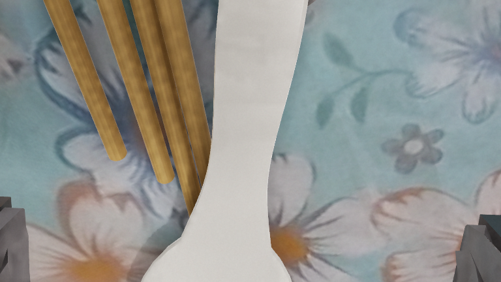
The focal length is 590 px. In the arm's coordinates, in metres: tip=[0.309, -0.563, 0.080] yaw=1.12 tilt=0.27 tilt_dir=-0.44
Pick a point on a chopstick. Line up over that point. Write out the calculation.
Chopstick: at (190, 92)
Going straight down, the gripper lands at: (248, 24)
Gap right in the picture ≈ -0.014 m
Gap up in the picture ≈ -0.026 m
Picture right, in the arm's axes = (cos(yaw), sin(yaw)) = (cos(1.12), sin(1.12)) = (0.436, 0.900)
Picture up, in the arm's axes = (-sin(yaw), cos(yaw)) = (-0.900, 0.436)
Move = gap right × picture right + gap up × picture up = -0.014 × (0.436, 0.900) + (-0.026) × (-0.900, 0.436) = (0.017, -0.024) m
New position = tip + move = (0.309, -0.563) + (0.017, -0.024) = (0.326, -0.587) m
Length of the move = √(0.017² + (-0.024)²) = 0.029 m
Lined up to begin with (within 0.02 m)? 0.029 ≥ 0.02, so no
